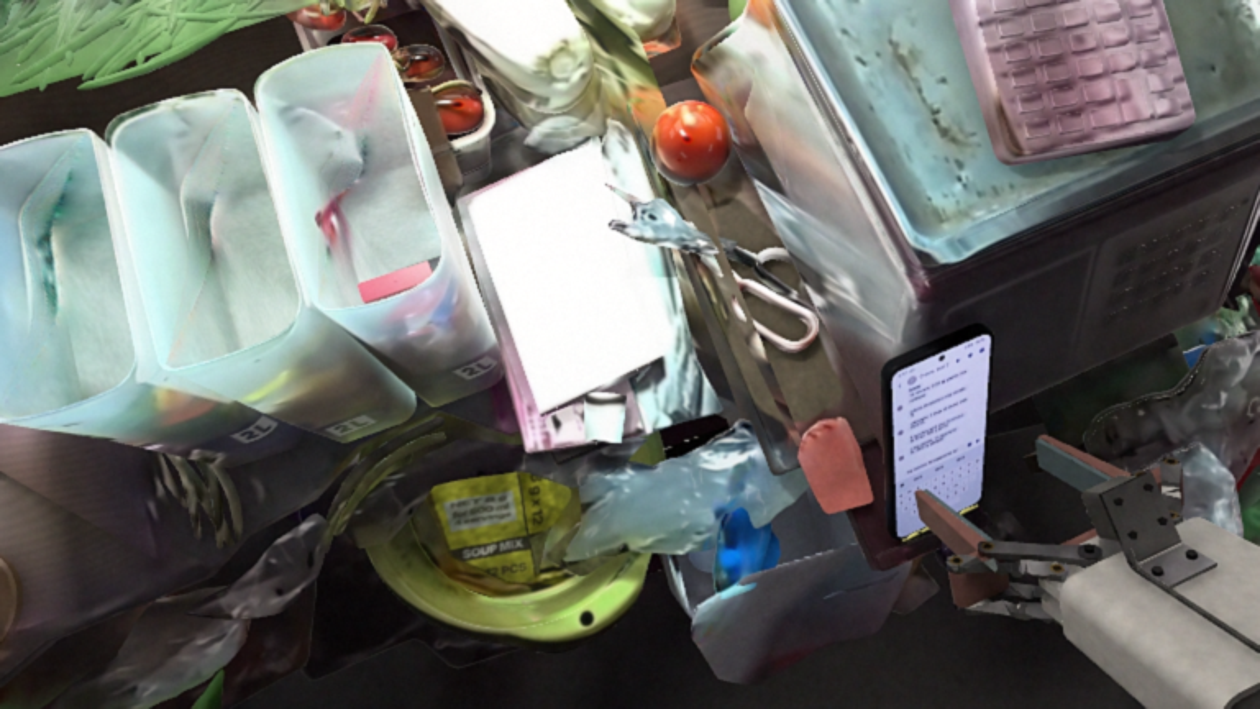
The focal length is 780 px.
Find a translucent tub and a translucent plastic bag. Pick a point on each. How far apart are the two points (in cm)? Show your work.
Translucent tub: pixel (222, 296), depth ≈ 50.4 cm
Translucent plastic bag: pixel (614, 522), depth ≈ 64.1 cm
Offset in the image plane ≈ 30.5 cm
Depth offset = 64.1 - 50.4 = 13.7 cm
Straight-line distance = √(offset in the image plane² + depth offset²) = √(30.5² + 13.7²) = 33.4 cm
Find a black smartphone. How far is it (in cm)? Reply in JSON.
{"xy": [945, 376], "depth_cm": 47.4}
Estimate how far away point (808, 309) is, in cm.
56.9
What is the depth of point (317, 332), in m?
0.434
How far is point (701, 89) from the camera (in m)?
0.609
